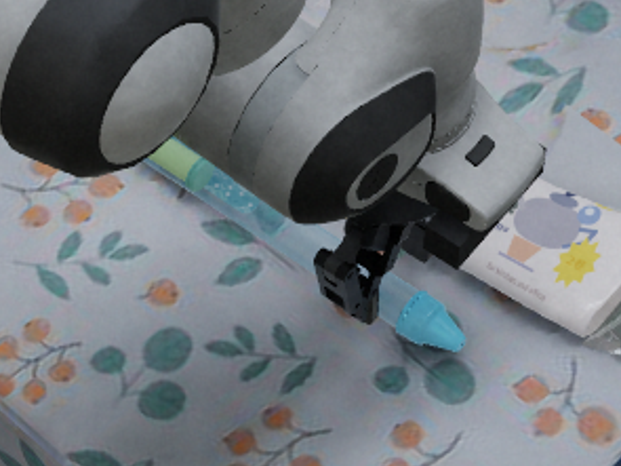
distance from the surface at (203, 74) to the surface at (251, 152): 0.36 m
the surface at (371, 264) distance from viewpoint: 1.62 m
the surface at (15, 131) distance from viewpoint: 1.02 m
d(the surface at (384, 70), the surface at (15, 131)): 0.41 m
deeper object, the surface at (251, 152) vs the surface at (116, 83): The surface at (251, 152)
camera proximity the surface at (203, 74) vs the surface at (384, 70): The surface at (203, 74)
